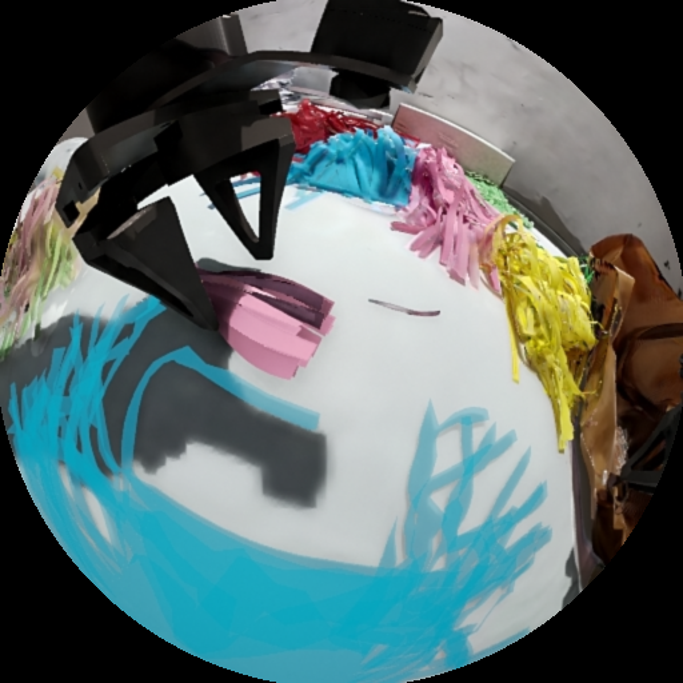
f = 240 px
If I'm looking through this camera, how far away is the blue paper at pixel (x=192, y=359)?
111 mm
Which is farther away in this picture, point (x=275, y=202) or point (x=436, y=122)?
point (x=436, y=122)
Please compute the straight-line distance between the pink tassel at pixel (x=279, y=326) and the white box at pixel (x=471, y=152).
707 mm
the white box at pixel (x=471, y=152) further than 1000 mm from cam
no
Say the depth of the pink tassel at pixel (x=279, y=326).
113 mm
